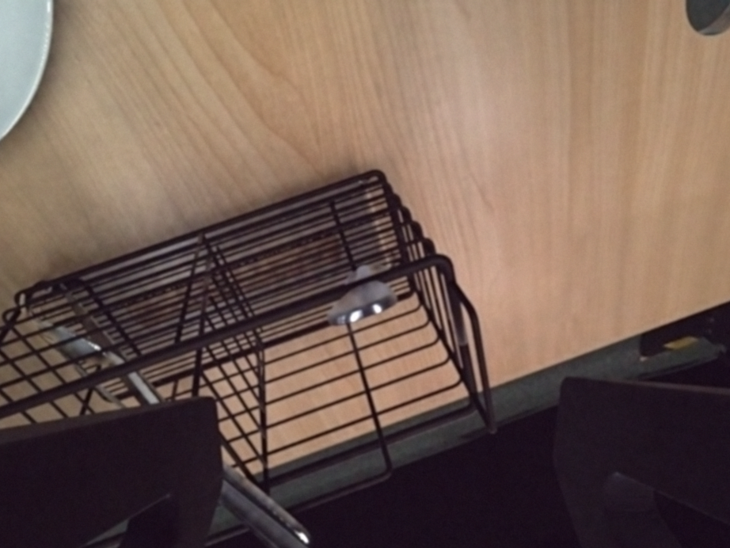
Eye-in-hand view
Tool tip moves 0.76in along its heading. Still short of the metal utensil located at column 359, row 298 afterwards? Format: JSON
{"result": true}
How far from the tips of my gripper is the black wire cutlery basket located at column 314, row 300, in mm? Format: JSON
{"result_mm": 93}
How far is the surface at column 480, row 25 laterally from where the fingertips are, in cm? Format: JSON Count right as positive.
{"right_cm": 5.1}
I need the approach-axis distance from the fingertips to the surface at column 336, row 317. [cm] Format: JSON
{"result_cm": 3.2}
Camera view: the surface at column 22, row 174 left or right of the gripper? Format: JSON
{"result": "left"}
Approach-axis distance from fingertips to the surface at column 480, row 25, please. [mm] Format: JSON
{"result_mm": 211}
